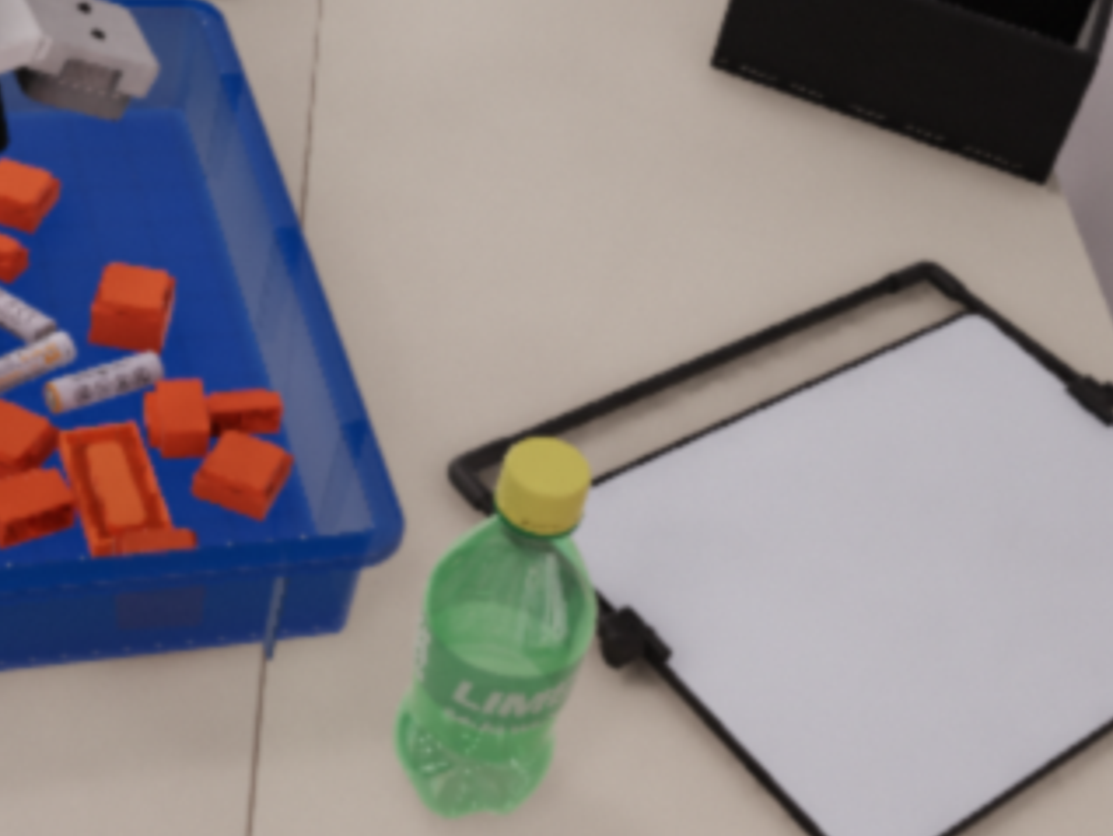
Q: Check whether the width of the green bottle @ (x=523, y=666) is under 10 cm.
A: yes
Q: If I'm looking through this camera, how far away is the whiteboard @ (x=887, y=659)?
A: Around 82 cm.
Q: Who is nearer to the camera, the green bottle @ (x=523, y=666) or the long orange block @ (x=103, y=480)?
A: The green bottle, by the look of it.
